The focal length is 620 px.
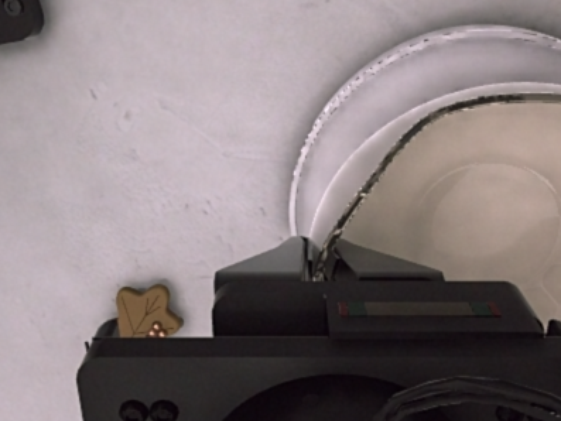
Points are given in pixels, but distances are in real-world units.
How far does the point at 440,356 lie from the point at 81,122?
9.74 inches

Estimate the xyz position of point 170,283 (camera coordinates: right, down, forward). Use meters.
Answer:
(-0.062, 0.041, 0.344)

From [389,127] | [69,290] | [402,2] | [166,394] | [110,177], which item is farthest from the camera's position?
[69,290]

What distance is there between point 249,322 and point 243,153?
0.580ft

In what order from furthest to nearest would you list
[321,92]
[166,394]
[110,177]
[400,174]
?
[110,177] → [321,92] → [400,174] → [166,394]

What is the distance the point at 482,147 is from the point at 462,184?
0.018m

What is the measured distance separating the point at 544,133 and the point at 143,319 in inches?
9.16

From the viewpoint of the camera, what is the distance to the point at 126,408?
121 mm

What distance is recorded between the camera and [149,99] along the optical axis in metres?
0.304

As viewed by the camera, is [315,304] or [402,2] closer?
[315,304]

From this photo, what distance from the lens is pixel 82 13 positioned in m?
0.291

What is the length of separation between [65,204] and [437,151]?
0.204 meters

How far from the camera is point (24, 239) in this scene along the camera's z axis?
34.8cm

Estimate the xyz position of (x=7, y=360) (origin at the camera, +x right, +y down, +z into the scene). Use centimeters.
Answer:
(-17.0, 9.4, 38.6)

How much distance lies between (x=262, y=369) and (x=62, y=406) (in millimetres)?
320

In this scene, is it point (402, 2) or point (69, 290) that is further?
point (69, 290)

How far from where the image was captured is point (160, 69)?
29.7 centimetres

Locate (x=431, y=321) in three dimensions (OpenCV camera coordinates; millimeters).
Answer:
(31, 23, 126)

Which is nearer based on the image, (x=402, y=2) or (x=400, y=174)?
(x=400, y=174)

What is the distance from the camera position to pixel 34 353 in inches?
14.96

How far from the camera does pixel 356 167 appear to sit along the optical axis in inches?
7.25

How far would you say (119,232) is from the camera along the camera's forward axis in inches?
13.25

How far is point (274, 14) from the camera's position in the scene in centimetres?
27.8
